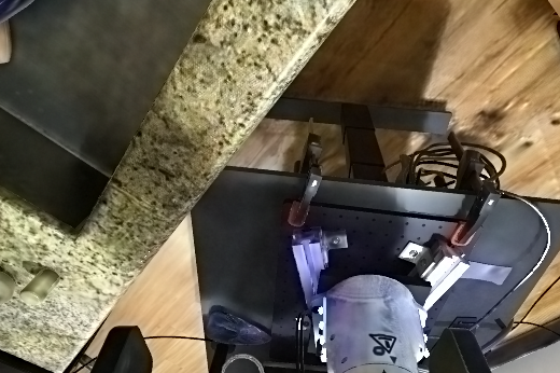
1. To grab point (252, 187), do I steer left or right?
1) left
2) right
1
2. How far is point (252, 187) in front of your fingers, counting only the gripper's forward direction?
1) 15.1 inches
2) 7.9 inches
1
